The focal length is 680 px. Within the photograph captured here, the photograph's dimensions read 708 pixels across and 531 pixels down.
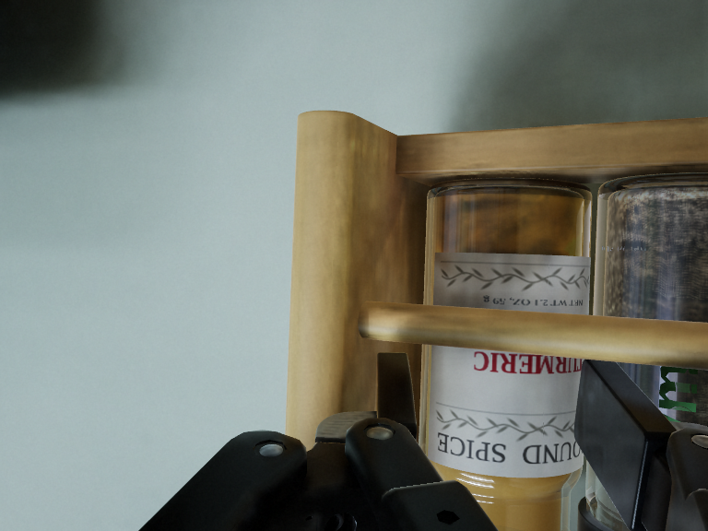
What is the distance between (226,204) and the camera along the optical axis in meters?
0.294

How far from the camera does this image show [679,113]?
0.701 ft

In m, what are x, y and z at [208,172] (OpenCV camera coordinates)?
(-0.064, -0.041, 0.299)

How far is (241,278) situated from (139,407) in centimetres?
8.3

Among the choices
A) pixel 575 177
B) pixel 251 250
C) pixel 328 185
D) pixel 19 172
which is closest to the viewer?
pixel 328 185

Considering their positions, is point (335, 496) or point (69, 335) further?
point (69, 335)

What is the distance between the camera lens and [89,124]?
33.2cm

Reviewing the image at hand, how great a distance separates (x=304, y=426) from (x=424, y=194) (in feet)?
0.270

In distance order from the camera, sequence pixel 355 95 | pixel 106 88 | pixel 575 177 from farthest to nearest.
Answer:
pixel 106 88 > pixel 355 95 > pixel 575 177

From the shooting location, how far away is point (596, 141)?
0.531ft

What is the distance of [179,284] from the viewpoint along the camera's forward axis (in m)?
0.306

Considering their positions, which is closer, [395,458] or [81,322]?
[395,458]

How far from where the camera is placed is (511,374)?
17.1 centimetres

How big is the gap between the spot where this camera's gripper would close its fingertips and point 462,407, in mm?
14

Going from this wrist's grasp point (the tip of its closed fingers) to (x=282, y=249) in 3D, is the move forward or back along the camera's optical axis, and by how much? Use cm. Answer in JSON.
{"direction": "forward", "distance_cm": 11.6}

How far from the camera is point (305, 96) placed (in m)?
0.277

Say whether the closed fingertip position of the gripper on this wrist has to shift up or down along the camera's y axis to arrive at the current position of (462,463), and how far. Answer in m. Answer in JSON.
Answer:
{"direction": "down", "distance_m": 0.021}

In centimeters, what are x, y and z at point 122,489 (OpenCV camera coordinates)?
(-10.9, 10.6, 32.0)

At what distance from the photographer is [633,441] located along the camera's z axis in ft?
0.427

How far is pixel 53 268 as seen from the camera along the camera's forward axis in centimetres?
34.3

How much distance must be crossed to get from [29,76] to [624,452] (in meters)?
0.339

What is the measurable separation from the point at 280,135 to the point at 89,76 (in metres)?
0.117

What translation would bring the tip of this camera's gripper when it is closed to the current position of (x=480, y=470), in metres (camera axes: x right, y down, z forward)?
(-0.001, 0.022, 0.008)

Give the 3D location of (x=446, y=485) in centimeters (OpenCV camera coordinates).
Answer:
(1.3, 3.1, 9.5)

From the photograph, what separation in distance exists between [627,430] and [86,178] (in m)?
0.282

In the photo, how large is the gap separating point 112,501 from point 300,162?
23.4cm
